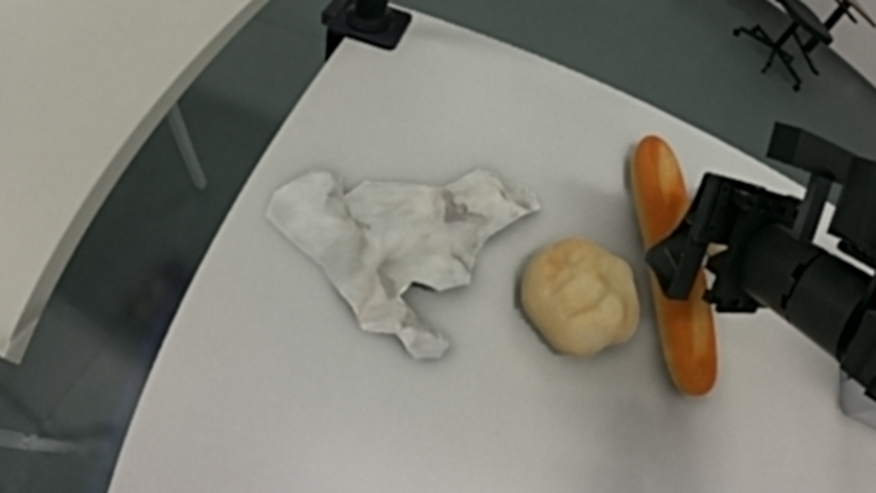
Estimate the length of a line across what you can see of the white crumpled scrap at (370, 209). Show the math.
Physical size: about 15.1 cm
Edge pixels: (310, 170), (469, 275)
Size in the image = sqrt((469 - 310)^2 + (275 - 170)^2) = 191 px
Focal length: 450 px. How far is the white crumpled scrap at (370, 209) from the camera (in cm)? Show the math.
Depth = focal length * physical size / size in the image = 450 * 15.1 / 191 = 35.6 cm
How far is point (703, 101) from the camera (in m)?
1.987
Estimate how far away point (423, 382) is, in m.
0.297
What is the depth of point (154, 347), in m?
0.838
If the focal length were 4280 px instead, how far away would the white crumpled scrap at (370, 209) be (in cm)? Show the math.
Depth = focal length * physical size / size in the image = 4280 * 15.1 / 191 = 338.4 cm
